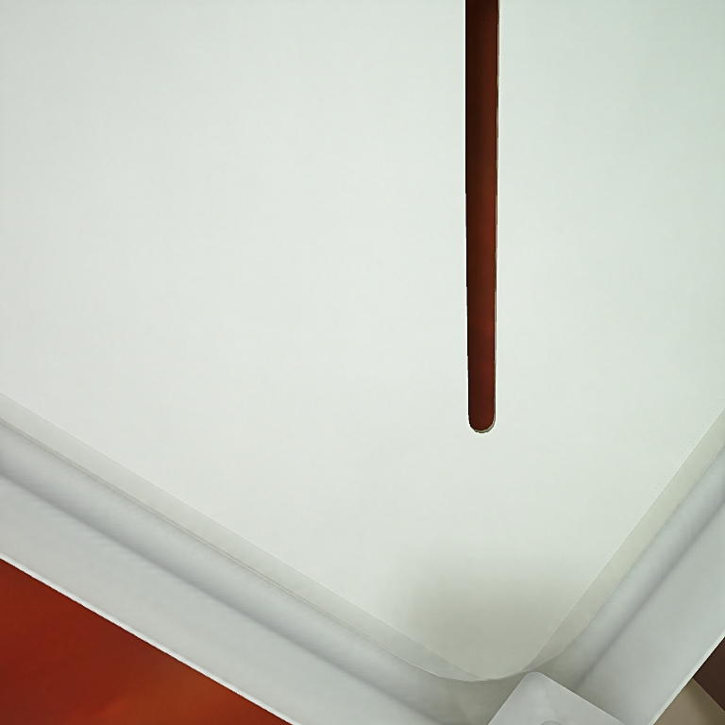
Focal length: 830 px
lens-to-spot at pixel (283, 192) distance = 123 mm.
depth diff the spot at pixel (251, 625) - the spot at pixel (704, 368) = 33 mm.
the spot at pixel (201, 84) distance from viewpoint = 120 mm.
depth reading for the spot at pixel (178, 358) = 129 mm.
